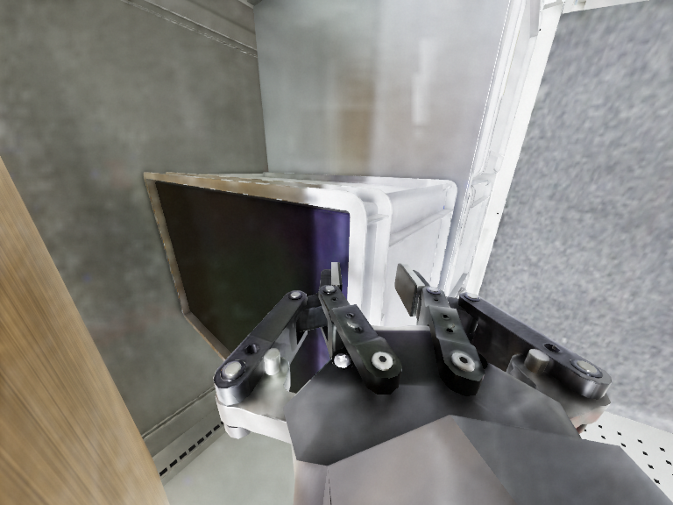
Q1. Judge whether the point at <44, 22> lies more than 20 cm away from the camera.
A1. yep

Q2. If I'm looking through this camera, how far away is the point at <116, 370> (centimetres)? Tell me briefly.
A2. 55.1 cm or so.

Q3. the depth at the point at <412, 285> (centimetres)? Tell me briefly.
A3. Somewhere near 13.5 cm.

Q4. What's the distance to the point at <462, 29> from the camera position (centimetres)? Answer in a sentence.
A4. I'd estimate 33.2 cm.

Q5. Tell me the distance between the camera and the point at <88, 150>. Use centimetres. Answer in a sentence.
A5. That's 43.0 cm.

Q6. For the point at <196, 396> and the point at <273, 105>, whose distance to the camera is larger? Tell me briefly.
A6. The point at <196, 396>, by depth.

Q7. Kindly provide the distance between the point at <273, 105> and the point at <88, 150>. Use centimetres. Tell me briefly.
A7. approx 42.5 cm

